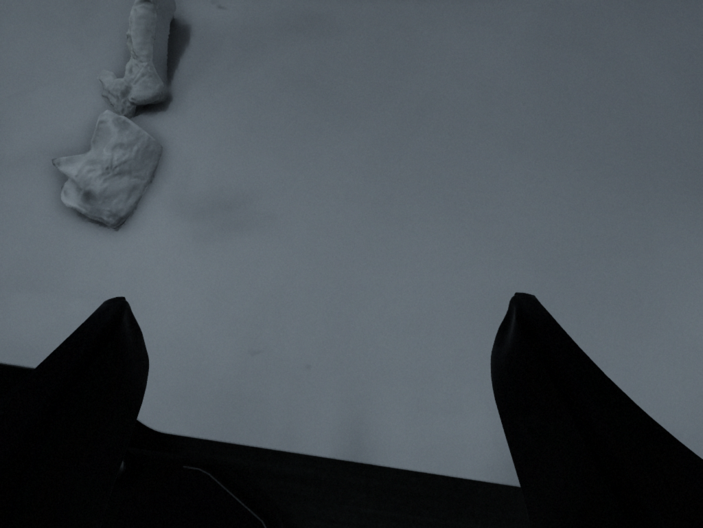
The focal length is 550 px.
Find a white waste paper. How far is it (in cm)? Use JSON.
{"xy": [108, 189], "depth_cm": 33.7}
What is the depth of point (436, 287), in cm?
35.1
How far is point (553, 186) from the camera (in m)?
0.377
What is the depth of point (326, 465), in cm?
102.0
